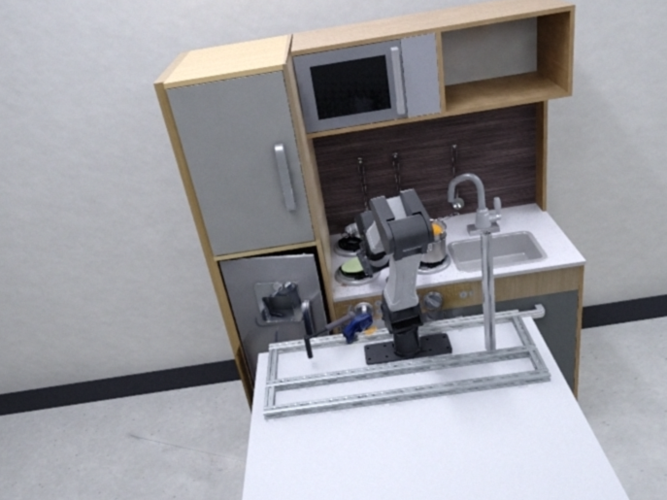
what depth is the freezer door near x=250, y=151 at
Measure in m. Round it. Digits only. 1.4
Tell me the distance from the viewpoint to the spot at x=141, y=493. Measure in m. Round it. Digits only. 1.9
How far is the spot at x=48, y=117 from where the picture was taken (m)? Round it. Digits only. 1.8
